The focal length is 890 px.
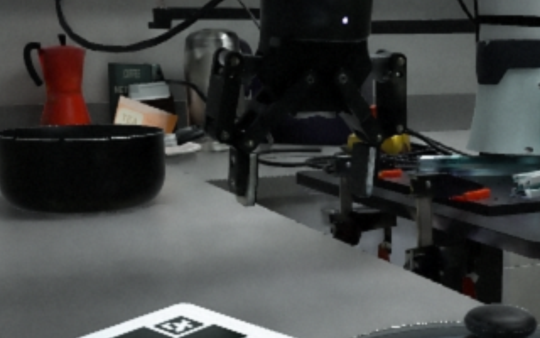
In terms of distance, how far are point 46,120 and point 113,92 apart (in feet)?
0.65

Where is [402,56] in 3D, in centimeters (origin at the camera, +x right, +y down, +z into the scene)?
(9.2, -7.8, 61.9)

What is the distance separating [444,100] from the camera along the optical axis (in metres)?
2.44

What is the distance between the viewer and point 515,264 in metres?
1.87

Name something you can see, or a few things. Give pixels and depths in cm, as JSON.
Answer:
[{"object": "red moka pot", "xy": [68, 70], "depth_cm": 194.2}, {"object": "black pot", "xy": [85, 178], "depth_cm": 121.5}]

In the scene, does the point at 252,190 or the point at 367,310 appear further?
the point at 367,310

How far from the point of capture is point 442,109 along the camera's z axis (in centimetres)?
244.5

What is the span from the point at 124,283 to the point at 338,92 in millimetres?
371

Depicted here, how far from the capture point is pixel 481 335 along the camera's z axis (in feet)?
1.81

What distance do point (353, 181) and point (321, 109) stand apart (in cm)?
7.1

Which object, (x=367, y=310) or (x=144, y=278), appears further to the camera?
(x=144, y=278)

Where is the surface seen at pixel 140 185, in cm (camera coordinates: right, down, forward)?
(-18.1, 2.3, 126.2)

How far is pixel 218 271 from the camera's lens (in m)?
0.92

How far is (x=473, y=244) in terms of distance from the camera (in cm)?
102.4

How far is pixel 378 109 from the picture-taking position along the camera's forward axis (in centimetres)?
64.4

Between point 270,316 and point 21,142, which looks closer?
point 270,316

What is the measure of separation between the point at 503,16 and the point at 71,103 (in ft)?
3.69

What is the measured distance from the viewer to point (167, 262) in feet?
3.14
